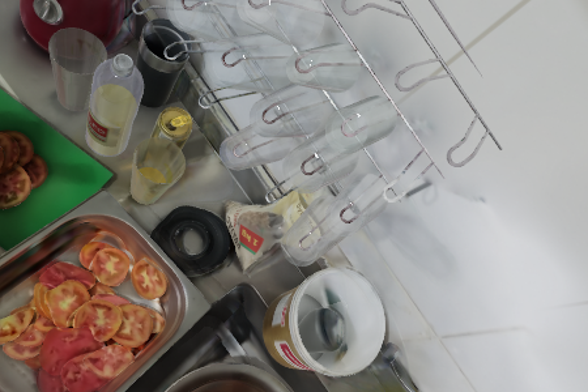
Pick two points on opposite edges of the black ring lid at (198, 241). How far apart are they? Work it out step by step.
Real size ≈ 13.6 cm
Opposite edges: (170, 211), (219, 265)
Size in the image = √((219 − 170)² + (265 − 211)²) = 73 px
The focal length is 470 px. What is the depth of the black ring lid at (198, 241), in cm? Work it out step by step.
Depth = focal length × real size ÷ size in the image = 470 × 13.6 ÷ 73 = 87.6 cm
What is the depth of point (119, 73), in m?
0.667
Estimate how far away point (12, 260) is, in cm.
68.2
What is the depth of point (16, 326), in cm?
72.1
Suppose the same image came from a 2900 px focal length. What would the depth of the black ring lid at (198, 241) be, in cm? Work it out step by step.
Depth = focal length × real size ÷ size in the image = 2900 × 13.6 ÷ 73 = 540.3 cm
